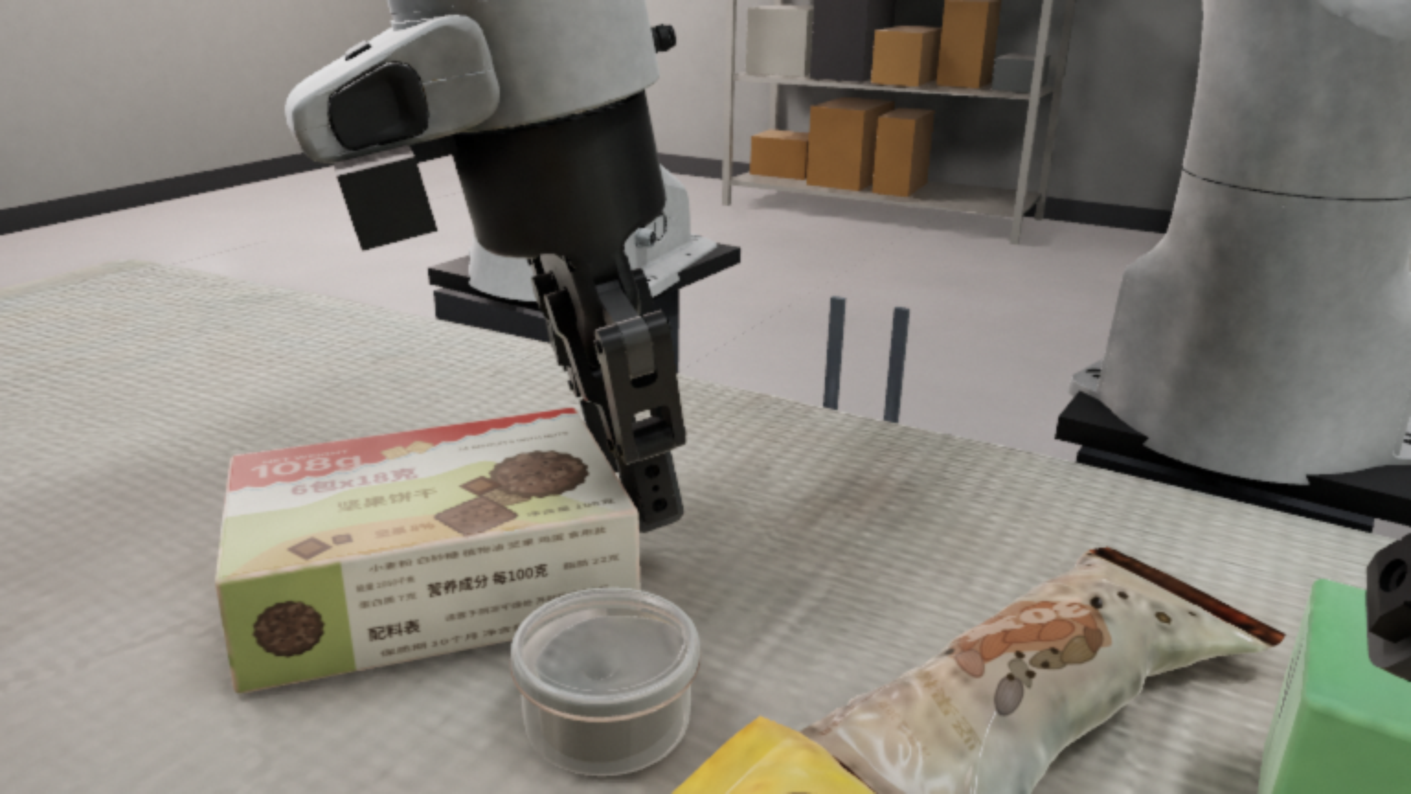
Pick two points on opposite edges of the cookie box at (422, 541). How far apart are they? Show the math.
True size ≈ 14.7 cm
Edges: (215, 578), (633, 504)
Apparent size = sqrt((633 - 215)^2 + (578 - 504)^2) = 424 px
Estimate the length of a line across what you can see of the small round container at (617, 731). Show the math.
True size ≈ 5.2 cm
Edges: (527, 737), (686, 728)
Apparent size = sqrt((686 - 527)^2 + (737 - 728)^2) = 159 px
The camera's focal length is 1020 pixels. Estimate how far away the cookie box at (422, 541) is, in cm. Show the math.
Depth = focal length * true size / apparent size = 1020 * 14.7 / 424 = 35.4 cm
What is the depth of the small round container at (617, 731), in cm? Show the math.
Depth = focal length * true size / apparent size = 1020 * 5.2 / 159 = 33.4 cm
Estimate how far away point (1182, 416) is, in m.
0.53
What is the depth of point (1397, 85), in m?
0.45
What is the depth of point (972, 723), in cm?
31.3
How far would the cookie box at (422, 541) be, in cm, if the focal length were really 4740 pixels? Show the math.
Depth = focal length * true size / apparent size = 4740 * 14.7 / 424 = 164.3 cm
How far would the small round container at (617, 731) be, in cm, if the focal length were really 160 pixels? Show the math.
Depth = focal length * true size / apparent size = 160 * 5.2 / 159 = 5.2 cm
